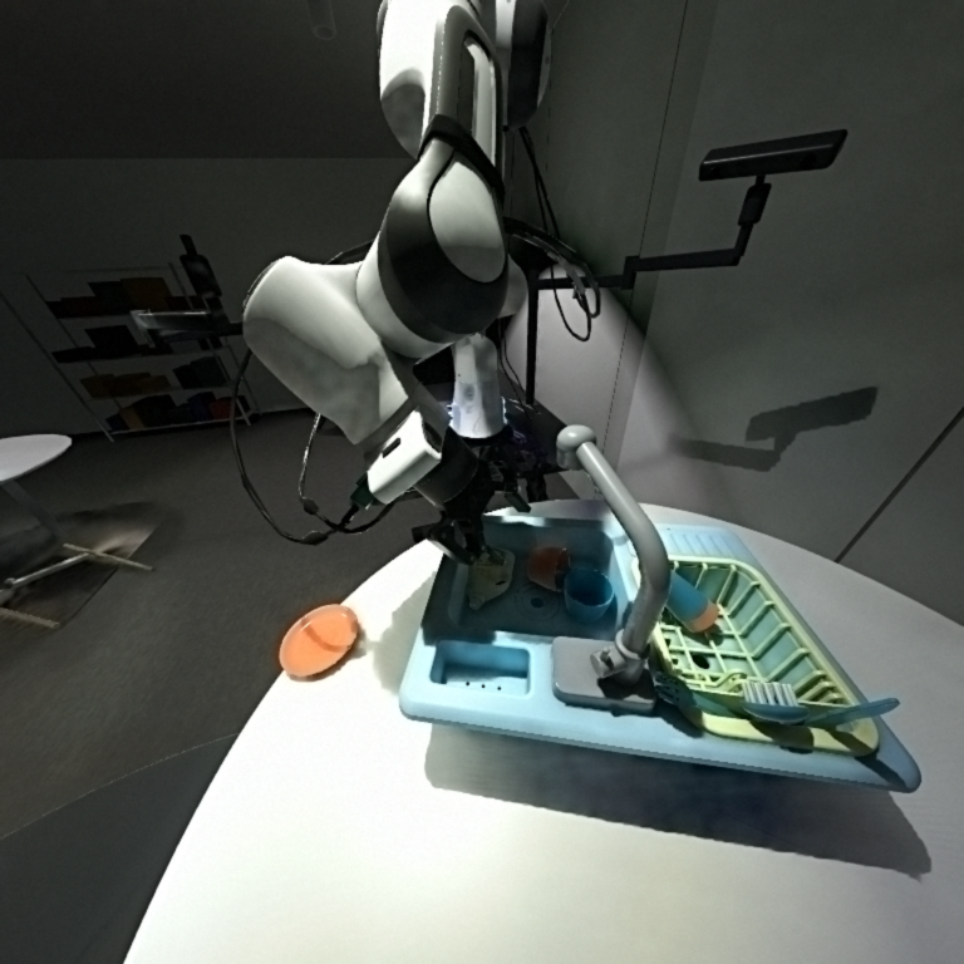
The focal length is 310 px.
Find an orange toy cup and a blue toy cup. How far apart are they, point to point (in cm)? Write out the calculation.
Orange toy cup: at (536, 565), depth ≈ 40.9 cm
Blue toy cup: at (593, 603), depth ≈ 40.2 cm
Offset across the image ≈ 8.7 cm
Depth offset = 40.9 − 40.2 = 0.7 cm
Straight-line distance = √(offset across the image² + depth offset²) = √(8.7² + 0.7²) = 8.7 cm
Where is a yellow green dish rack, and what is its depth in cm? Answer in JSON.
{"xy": [726, 727], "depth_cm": 23.6}
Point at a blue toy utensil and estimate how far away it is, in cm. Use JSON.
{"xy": [786, 707], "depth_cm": 21.7}
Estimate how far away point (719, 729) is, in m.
0.235
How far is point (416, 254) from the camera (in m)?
0.194
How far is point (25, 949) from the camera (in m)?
0.389
